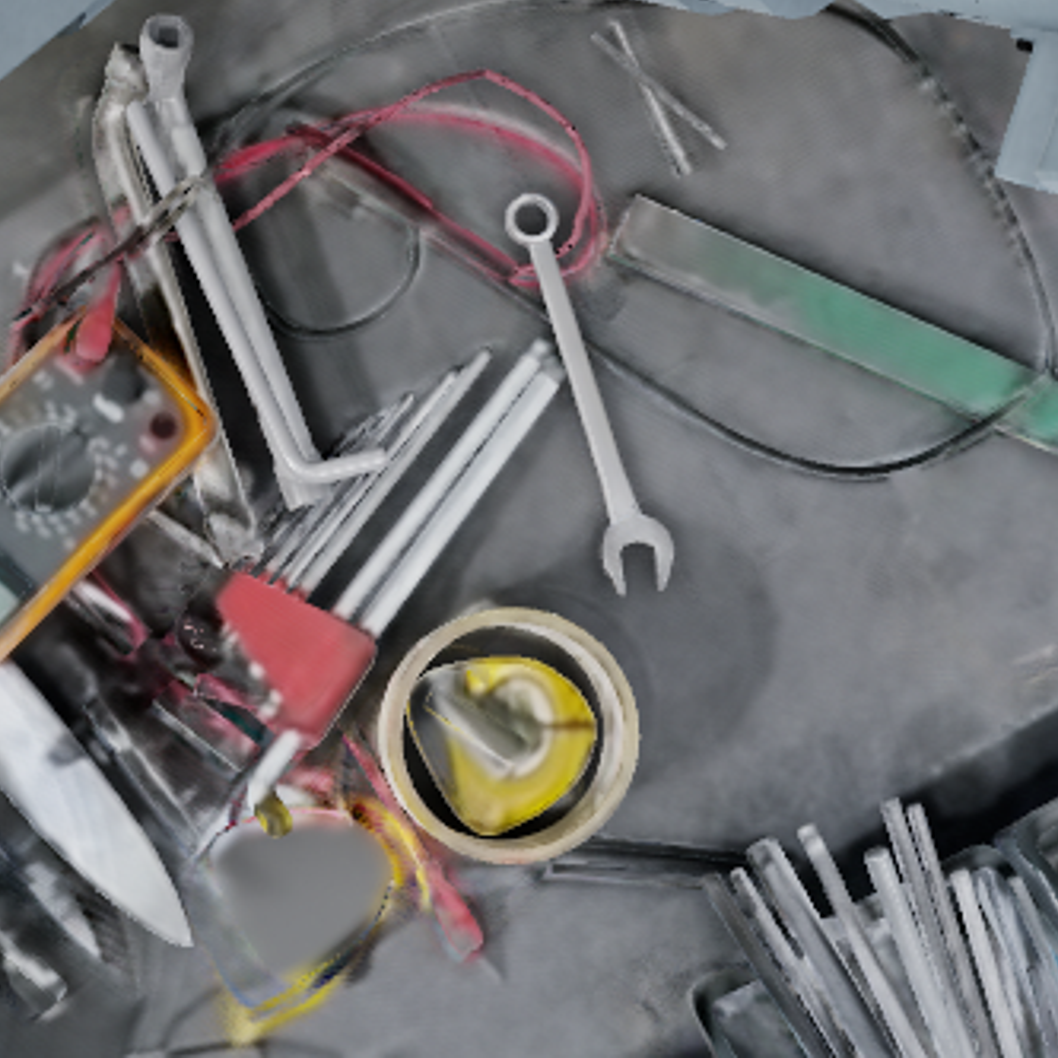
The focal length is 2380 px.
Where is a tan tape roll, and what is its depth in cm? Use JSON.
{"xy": [595, 662], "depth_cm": 85.6}
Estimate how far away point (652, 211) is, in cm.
91.2
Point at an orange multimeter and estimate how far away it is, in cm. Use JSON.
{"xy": [58, 440], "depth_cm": 84.6}
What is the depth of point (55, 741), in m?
0.86
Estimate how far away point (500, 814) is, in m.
0.86
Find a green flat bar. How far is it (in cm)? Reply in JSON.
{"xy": [799, 293], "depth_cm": 91.5}
